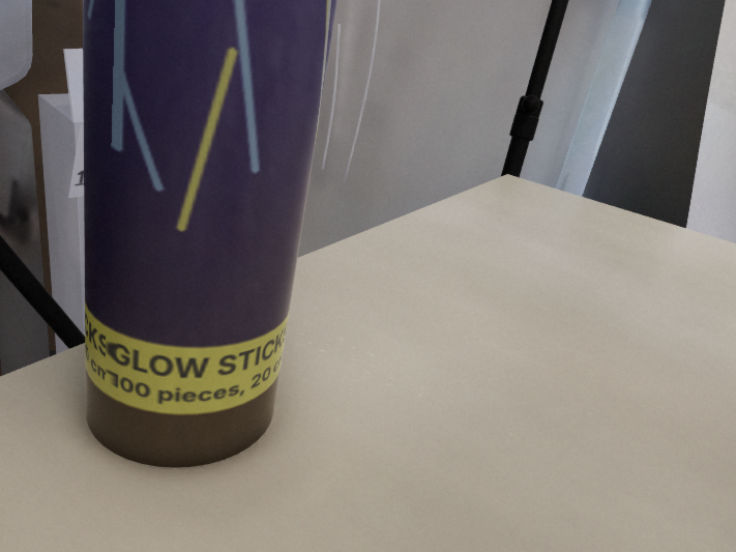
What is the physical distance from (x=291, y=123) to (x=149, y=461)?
103mm

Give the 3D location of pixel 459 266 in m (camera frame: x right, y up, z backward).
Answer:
(0.057, 0.006, -0.357)

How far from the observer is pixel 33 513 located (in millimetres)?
144

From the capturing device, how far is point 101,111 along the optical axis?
0.130 metres

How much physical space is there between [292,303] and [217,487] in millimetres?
118

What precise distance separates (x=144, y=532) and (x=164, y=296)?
0.197 feet

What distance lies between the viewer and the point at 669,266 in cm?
44.6

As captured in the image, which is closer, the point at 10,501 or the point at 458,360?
the point at 10,501

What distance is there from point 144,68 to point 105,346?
0.243 feet

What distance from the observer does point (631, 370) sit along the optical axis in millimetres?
275

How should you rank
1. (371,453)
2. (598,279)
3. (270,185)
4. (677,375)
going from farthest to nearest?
(598,279) > (677,375) > (371,453) > (270,185)

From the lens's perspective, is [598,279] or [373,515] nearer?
[373,515]

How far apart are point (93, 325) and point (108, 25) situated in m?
0.077

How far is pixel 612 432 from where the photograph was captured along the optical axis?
8.82 inches

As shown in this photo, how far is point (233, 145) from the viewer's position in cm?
13.0

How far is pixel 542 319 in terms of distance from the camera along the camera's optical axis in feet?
1.014

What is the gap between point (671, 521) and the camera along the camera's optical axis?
18.4 centimetres

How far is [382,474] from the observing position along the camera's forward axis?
0.179 metres

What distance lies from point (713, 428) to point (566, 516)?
0.351 feet

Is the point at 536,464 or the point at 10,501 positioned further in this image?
the point at 536,464

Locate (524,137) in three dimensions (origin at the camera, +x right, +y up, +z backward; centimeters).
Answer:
(19.7, 17.5, -71.5)

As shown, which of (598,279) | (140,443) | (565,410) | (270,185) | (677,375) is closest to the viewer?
(270,185)

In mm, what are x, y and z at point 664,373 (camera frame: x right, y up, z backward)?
(146, -48, -279)
